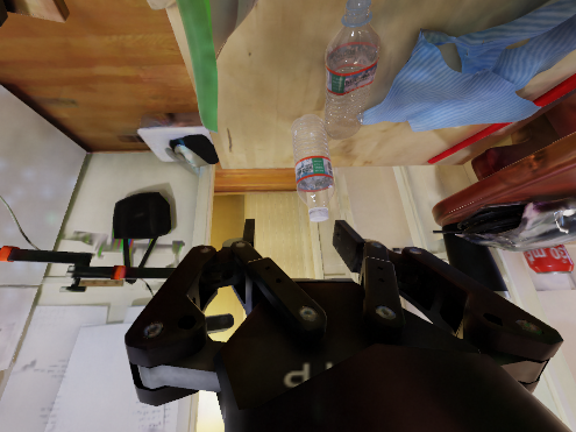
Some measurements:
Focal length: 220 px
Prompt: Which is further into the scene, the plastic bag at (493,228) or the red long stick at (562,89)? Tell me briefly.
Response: The plastic bag sits farther back.

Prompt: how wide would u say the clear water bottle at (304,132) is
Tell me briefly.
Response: Around 6.3 centimetres across.

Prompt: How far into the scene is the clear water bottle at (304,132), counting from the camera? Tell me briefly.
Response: The camera is 39.0 centimetres from the clear water bottle at (304,132).

